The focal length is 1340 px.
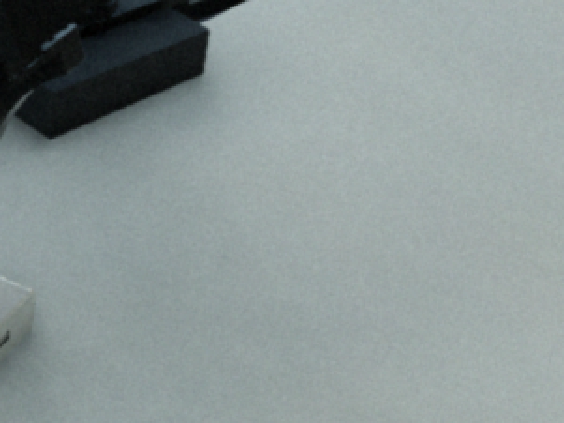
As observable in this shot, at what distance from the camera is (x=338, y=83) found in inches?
37.07

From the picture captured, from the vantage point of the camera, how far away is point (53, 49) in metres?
0.599

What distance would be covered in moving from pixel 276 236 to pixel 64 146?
148 mm

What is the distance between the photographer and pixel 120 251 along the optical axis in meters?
0.752

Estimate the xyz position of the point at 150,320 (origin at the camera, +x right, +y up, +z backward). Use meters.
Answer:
(-0.070, -0.058, -0.710)

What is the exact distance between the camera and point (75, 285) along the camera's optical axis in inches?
28.47

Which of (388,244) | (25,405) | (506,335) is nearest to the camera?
(25,405)

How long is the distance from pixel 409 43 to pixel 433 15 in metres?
0.056

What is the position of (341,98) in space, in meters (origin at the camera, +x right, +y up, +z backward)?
(0.041, 0.078, -0.926)

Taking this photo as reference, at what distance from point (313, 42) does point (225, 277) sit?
0.292 metres

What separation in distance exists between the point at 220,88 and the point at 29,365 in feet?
0.996

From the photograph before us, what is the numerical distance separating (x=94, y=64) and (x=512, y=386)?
0.330m

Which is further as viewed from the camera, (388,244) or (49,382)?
(388,244)

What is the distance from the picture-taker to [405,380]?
704 mm

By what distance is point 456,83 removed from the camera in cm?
96.7

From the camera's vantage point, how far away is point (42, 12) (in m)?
0.515

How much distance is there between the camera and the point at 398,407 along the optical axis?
687 mm

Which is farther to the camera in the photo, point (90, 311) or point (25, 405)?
point (90, 311)

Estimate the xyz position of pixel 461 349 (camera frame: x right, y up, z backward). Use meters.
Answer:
(0.097, -0.074, -0.731)

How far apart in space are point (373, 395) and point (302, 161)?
20.9 cm

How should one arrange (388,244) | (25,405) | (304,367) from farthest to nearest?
(388,244)
(304,367)
(25,405)

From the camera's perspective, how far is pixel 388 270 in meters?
0.777

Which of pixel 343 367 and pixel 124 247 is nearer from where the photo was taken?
pixel 343 367
